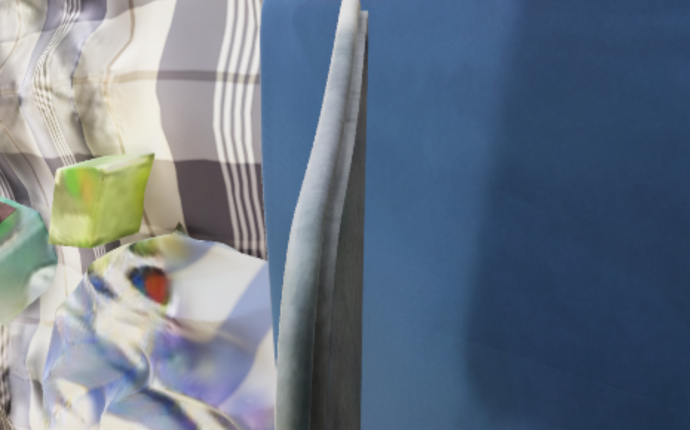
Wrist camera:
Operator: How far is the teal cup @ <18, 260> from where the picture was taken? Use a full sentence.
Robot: Along the camera's viewing axis, the teal cup @ <18, 260> is 1249 mm out.
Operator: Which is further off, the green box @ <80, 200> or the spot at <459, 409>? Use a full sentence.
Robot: In this photo, of the green box @ <80, 200> and the spot at <459, 409>, the more distant one is the green box @ <80, 200>.
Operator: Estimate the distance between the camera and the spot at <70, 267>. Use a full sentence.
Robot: The spot at <70, 267> sits 1243 mm from the camera.
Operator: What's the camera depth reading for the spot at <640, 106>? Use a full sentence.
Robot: From the viewpoint of this photo, the spot at <640, 106> is 360 mm away.
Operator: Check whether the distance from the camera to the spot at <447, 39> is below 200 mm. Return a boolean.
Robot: False
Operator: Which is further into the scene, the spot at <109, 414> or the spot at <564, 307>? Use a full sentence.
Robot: Between the spot at <564, 307> and the spot at <109, 414>, the one that lies farther from the camera is the spot at <109, 414>.
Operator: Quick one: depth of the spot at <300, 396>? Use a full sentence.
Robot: From where the picture was taken, the spot at <300, 396> is about 172 mm away.
